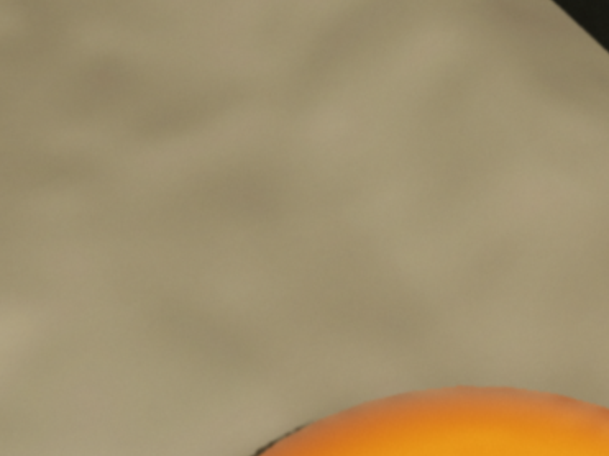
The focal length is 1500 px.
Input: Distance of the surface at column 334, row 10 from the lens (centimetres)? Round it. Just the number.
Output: 35
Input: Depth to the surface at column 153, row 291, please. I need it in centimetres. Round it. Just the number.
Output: 30
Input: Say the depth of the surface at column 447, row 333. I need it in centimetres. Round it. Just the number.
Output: 29
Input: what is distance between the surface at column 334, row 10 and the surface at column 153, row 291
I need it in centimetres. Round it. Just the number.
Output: 9
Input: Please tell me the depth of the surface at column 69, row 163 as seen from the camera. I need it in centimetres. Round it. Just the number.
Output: 33
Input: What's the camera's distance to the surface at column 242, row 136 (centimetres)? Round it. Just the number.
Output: 33
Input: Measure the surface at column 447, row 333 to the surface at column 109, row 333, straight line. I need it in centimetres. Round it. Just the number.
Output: 7
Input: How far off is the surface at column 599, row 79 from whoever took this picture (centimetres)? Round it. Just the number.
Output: 33
